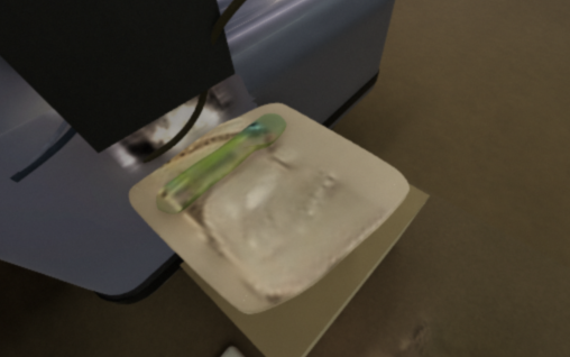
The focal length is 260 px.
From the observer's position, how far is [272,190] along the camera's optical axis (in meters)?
0.27

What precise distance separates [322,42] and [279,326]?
1.308 ft

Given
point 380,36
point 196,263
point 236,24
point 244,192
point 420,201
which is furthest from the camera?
point 380,36

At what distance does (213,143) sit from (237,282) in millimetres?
162

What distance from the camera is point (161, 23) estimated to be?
0.20m

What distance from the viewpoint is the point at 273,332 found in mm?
314

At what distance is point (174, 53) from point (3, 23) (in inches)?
3.63

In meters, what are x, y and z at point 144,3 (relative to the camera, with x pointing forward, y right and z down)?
(0.187, -0.093, -0.117)

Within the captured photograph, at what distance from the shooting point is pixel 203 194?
0.886ft

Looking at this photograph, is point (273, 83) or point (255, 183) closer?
point (255, 183)

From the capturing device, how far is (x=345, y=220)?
0.24 m

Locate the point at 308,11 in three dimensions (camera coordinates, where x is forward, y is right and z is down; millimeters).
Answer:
(374, 36, -234)

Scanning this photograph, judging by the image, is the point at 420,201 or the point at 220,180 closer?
the point at 220,180

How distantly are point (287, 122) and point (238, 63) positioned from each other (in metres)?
0.09

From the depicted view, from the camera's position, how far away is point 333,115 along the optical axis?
0.56m

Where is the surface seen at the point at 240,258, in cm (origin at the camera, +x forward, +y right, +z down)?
(22.8, -3.6, 7.0)

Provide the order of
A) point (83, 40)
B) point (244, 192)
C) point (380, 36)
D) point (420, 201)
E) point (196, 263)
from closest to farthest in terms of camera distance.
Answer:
1. point (83, 40)
2. point (196, 263)
3. point (244, 192)
4. point (420, 201)
5. point (380, 36)

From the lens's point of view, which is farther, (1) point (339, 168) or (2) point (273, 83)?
(2) point (273, 83)

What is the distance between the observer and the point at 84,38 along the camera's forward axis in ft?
0.58

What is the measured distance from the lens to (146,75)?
213mm

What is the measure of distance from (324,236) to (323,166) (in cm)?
7.9

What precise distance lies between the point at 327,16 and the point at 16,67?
14.35 inches

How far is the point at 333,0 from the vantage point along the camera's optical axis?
0.40 meters
